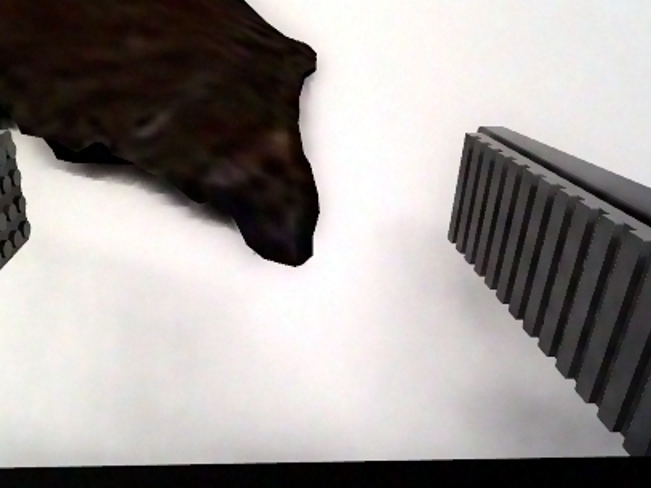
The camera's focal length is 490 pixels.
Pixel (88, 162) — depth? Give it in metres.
About 0.140 metres.

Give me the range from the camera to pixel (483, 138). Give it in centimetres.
About 8.9 centimetres.

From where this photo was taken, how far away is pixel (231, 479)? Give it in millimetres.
About 24 millimetres.

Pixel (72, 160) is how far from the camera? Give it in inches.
About 5.5 inches.

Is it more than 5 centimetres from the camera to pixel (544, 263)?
Yes.

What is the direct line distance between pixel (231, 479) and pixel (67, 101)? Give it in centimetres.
About 13.1 centimetres.

